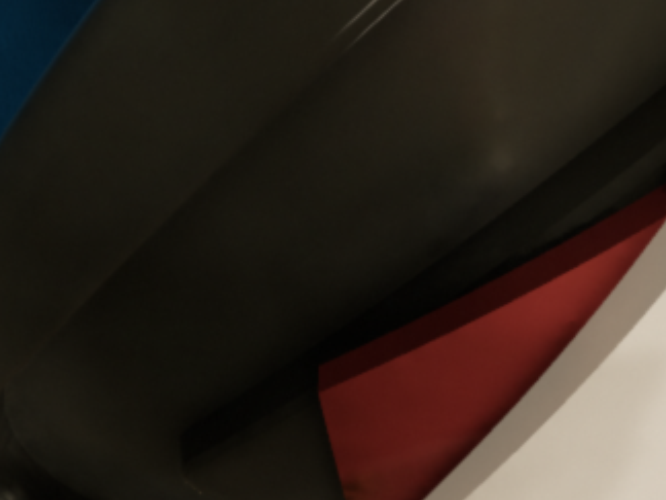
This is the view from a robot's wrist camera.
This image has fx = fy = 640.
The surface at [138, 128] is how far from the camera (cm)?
Approximately 7.3 centimetres.
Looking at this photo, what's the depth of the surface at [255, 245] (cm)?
Estimated at 10.9 centimetres.
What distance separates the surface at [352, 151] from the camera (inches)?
Looks like 3.8 inches.
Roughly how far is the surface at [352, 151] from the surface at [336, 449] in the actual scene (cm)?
Just about 5.6 centimetres.
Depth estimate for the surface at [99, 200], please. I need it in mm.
Approximately 80 millimetres.
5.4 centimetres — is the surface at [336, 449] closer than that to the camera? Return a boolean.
false
